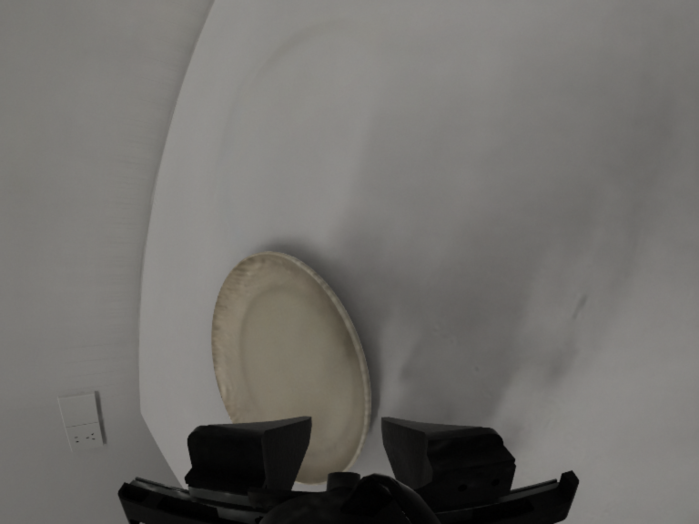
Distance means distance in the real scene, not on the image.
Distance, the spot at [365, 186] to the spot at [485, 113]?
Answer:
9.3 centimetres.
Estimate how far from the lens the spot at [450, 342] is.
Answer:
18.6 centimetres.
9 centimetres: is the spot at [411, 304] farther than that from the camera?
Answer:
Yes.
closer one? the spot at [641, 199] / the spot at [365, 186]
Answer:
The spot at [641, 199].
